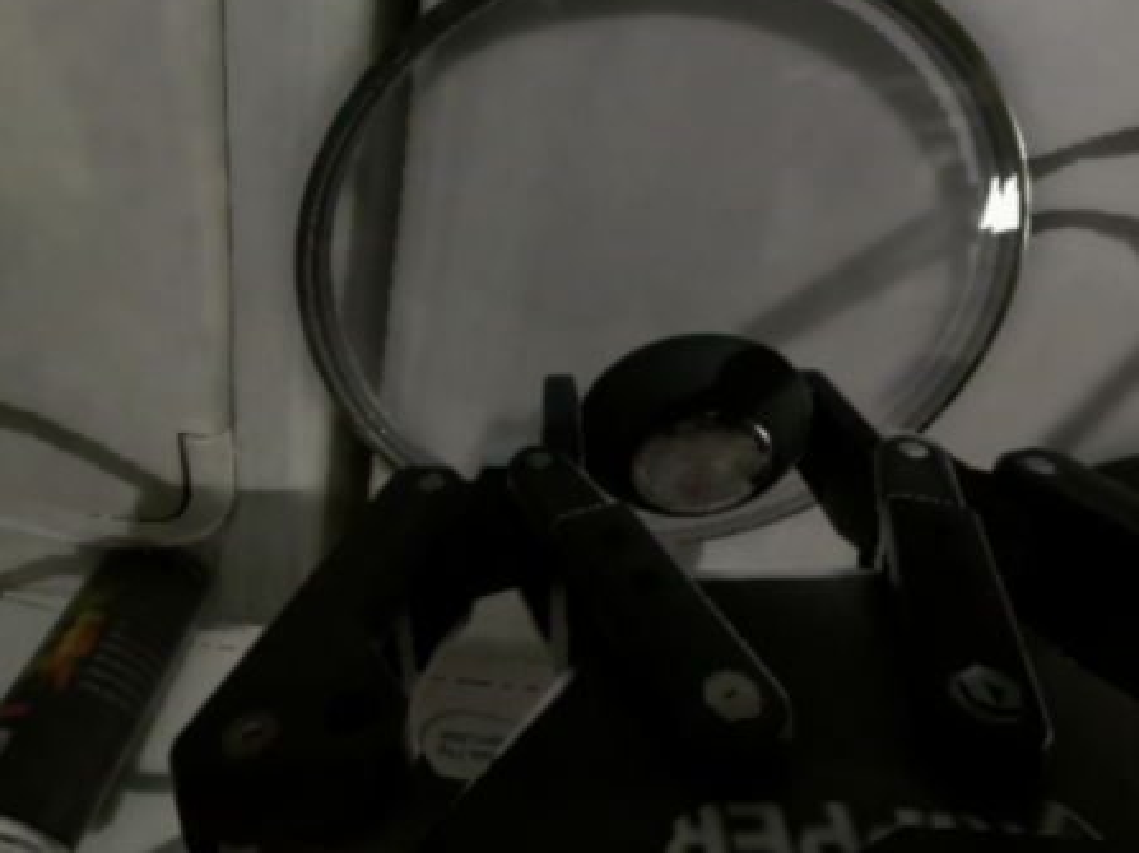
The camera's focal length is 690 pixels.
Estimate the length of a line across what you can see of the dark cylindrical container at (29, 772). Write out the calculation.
Physical span ≈ 4.1 cm
Edge pixels: (13, 682), (123, 761)
Span in the image = sqrt((123 - 13)^2 + (761 - 682)^2) = 135 px
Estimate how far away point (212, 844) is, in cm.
7.5
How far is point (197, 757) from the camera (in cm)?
6.8
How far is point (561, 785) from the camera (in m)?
0.067
